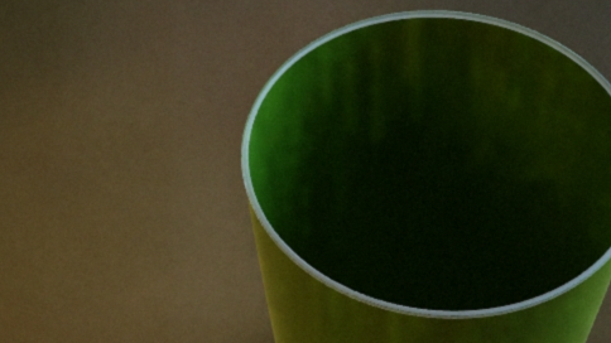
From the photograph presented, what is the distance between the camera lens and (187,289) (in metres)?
0.67

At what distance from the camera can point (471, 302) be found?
0.66 m

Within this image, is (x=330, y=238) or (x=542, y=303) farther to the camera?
(x=330, y=238)

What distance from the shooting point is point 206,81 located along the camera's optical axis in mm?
707

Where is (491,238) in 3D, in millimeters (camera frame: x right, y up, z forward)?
(40, -14, 642)

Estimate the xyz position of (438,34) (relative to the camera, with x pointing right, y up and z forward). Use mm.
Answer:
(27, 28, 609)

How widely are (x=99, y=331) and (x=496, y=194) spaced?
94 mm

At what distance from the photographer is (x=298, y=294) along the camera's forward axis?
572 millimetres

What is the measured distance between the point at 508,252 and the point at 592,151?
0.143 feet

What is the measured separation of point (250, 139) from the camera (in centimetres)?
58.9

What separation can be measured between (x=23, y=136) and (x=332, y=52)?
115mm

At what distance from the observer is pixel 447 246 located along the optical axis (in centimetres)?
64.7

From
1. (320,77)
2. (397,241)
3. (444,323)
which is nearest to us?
(444,323)

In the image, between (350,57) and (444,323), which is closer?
(444,323)

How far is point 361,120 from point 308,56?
0.03 m

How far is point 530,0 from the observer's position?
72.7 centimetres

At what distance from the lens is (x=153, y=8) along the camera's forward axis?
721mm
